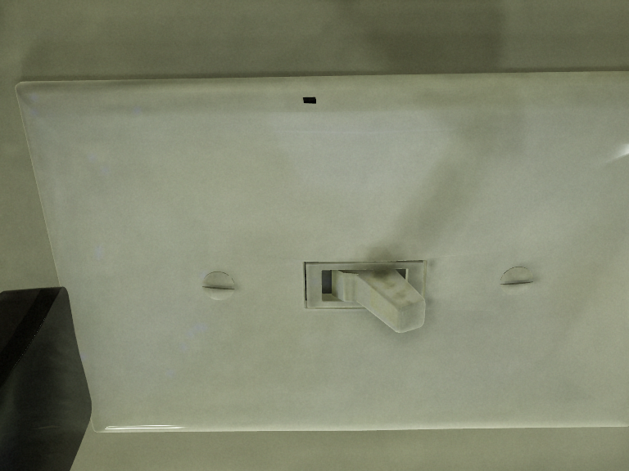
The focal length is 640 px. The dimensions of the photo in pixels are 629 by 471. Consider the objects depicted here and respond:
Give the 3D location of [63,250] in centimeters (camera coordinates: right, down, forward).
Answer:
(-4.9, 0.3, 12.6)

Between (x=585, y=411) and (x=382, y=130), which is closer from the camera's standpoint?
(x=382, y=130)

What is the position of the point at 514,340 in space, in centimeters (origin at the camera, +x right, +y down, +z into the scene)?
(4.2, 2.2, 13.6)

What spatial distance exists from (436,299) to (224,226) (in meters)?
0.045

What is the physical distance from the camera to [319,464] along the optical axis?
159mm

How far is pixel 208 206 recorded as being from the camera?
4.80 inches

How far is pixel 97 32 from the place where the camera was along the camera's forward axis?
0.369ft

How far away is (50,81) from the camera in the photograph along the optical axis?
0.380ft

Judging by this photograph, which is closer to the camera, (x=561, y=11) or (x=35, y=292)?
(x=35, y=292)

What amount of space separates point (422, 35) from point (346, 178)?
28 millimetres

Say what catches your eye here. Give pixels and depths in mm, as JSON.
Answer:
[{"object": "light switch toggle", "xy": [395, 292], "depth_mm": 121}]

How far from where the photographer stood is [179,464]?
15.9 cm

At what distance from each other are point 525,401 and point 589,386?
1.4 centimetres

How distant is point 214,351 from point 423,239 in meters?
0.050

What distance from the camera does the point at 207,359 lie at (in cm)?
13.8

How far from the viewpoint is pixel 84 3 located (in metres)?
0.110

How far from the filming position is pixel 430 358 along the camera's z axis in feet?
0.450
